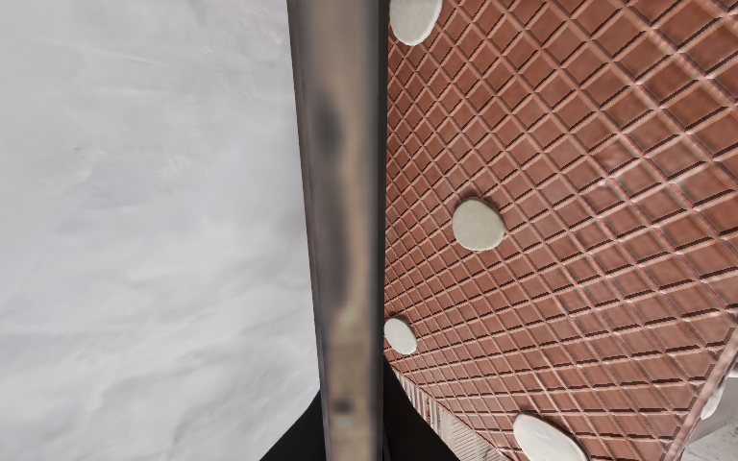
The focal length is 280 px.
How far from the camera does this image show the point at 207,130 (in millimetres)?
262

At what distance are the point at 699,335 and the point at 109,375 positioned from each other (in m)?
0.40

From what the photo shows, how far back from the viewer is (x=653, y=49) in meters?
0.12

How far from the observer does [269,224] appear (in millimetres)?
308

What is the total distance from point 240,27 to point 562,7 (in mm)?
267

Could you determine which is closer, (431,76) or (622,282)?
(622,282)

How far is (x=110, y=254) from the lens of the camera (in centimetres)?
23.1

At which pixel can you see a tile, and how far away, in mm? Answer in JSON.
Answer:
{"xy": [356, 77], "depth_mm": 19}

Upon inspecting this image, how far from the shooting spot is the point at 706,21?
0.11 metres

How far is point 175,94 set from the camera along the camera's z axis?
0.803ft

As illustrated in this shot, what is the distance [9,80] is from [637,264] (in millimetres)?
401

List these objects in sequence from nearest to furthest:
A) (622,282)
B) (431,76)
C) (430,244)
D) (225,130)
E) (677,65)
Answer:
(677,65)
(622,282)
(431,76)
(430,244)
(225,130)

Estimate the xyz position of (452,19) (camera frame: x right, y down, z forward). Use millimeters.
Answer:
(54, -137, 182)

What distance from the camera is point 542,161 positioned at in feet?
0.54

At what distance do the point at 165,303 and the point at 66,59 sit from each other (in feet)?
0.66

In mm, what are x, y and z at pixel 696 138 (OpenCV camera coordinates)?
(140, -39, 120)

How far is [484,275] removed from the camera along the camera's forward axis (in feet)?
0.69

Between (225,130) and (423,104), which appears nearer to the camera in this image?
(423,104)
